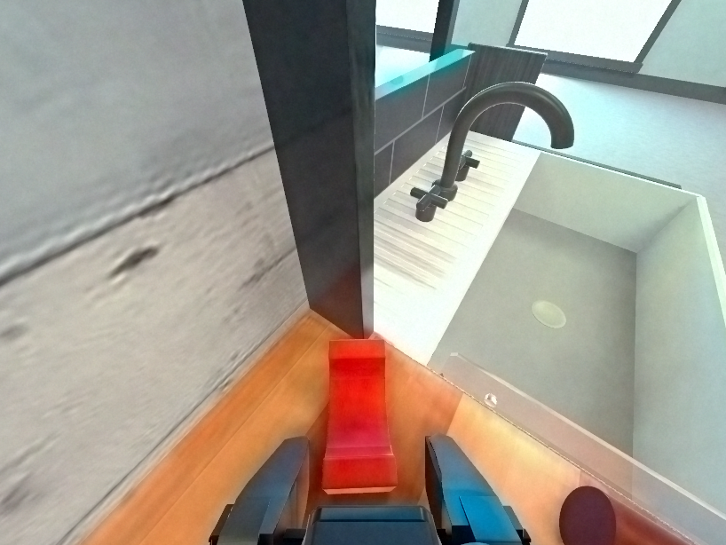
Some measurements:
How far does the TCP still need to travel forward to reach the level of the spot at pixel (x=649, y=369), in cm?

~11.7cm

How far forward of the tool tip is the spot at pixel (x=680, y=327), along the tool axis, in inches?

~4.2in

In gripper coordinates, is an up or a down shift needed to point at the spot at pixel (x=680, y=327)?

up

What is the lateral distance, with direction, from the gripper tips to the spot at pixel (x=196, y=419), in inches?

left by 3.5in

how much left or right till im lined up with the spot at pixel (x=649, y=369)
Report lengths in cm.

right by 24.8cm

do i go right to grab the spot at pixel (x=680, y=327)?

yes

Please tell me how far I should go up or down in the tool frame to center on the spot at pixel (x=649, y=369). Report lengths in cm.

down by 1.9cm

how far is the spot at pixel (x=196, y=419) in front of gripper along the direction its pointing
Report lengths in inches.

~0.7in

